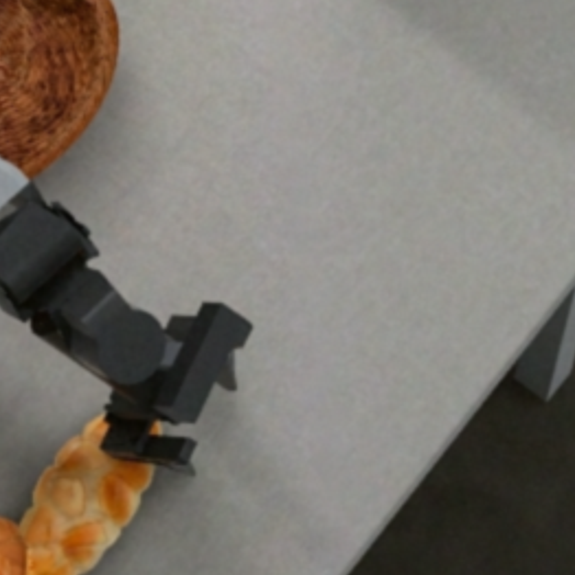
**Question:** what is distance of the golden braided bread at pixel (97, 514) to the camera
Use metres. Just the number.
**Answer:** 3.21

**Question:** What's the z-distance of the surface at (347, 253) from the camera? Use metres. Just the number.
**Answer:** 3.32

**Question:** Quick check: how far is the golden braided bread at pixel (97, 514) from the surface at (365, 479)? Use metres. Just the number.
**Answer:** 0.22

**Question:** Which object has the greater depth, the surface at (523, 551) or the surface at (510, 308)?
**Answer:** surface at (523, 551)

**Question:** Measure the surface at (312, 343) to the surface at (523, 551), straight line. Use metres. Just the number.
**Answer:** 0.82

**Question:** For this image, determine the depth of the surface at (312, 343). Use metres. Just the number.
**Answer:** 3.29

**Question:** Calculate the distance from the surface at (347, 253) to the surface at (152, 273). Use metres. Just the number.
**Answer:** 0.16

